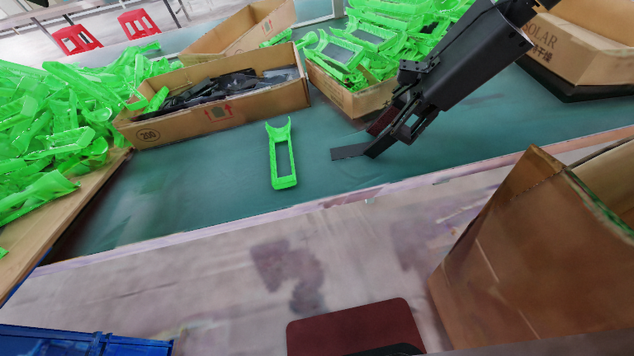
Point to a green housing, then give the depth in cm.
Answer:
(314, 38), 77.7 cm

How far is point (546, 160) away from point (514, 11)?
203 mm

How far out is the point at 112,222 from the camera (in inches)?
15.78

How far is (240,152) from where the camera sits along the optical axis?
0.468 metres

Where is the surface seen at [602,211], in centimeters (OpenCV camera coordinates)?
(32.2, 3.8, 25.4)

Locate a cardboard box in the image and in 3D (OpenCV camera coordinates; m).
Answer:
(270, 105), at (-0.105, -0.162, 0.505)

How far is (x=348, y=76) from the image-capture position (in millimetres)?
407

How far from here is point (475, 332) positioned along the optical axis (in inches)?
23.50

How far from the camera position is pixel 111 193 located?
45.1 centimetres

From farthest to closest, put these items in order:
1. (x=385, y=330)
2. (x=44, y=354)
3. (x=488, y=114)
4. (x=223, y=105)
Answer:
(x=385, y=330) → (x=44, y=354) → (x=223, y=105) → (x=488, y=114)

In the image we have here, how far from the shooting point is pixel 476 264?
527 millimetres

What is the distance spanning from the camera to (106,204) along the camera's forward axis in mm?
433

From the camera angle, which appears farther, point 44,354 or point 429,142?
point 44,354

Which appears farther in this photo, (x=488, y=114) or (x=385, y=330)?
(x=385, y=330)

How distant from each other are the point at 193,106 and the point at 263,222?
0.291 m

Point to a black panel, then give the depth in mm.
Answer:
(349,149), 416 mm

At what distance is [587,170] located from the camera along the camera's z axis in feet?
1.278

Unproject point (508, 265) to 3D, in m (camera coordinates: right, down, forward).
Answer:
(0.360, 0.165, 0.422)

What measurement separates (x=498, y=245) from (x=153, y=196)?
0.669m

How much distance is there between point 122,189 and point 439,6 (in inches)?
27.31
